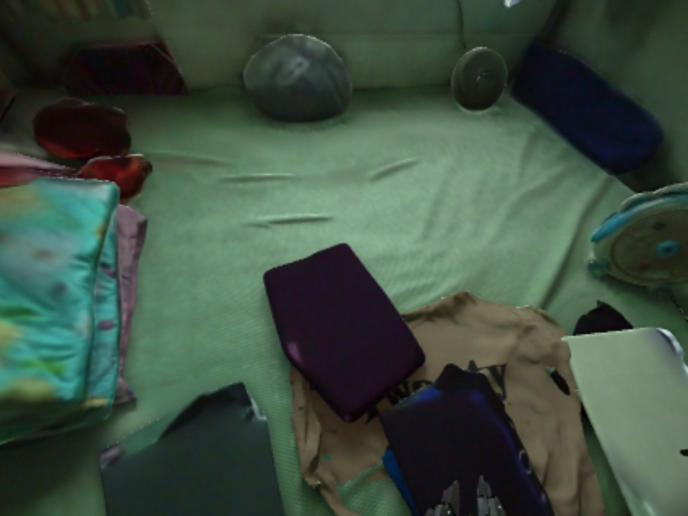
1. Can you tell how far the maroon cushion located at (127, 70) is from the camera? Measure in m. Roughly is fine.
approximately 1.04 m
2. Depth of the spot at (83, 91) from the viewer? Measure in m. Roughly is fine.
approximately 1.05 m
3. Distance of the spot at (202, 440) from the lens? Measure in m. Roughly is fine.
approximately 0.47 m
4. Please tell me the depth of the spot at (80, 94) as seen from the camera. Measure in m. Roughly is fine.
approximately 1.05 m
5. Could you figure out which of the spot at (584, 336) and the spot at (176, 419) is farther away?
the spot at (584, 336)
6. Checking: how far is the spot at (443, 424) from my camera right now? Measure in m. Roughly is fine.
approximately 0.48 m
7. How far does the spot at (258, 458) lie from the point of view of this shot? Measure in m. Roughly is fine.
approximately 0.46 m
